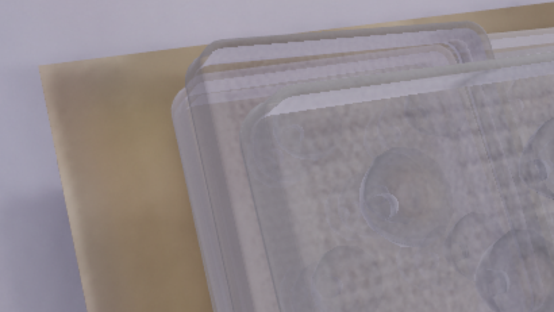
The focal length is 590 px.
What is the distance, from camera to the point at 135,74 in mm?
207

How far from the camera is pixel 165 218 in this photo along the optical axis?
19.8cm

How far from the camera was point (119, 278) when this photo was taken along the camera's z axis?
19.0 centimetres

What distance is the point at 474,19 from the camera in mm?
260

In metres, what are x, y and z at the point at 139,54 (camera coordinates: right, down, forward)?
(-0.048, -0.036, 0.210)

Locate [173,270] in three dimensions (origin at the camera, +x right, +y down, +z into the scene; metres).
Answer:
(-0.033, 0.037, 0.195)

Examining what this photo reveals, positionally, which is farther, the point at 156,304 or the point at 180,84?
the point at 180,84

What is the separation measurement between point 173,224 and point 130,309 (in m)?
0.03

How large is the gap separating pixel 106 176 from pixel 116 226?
17 millimetres

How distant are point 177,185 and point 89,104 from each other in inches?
1.56

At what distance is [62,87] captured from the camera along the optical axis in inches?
7.84

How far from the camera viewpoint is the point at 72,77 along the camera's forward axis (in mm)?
201

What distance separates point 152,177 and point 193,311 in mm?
46

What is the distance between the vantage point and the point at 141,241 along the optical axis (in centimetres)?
19.4

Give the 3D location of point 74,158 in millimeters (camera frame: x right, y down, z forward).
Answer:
(-65, 1, 195)

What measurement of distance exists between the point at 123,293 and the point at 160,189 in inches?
1.38

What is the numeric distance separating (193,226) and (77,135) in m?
0.05

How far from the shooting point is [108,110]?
0.20 metres

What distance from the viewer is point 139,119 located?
0.669ft
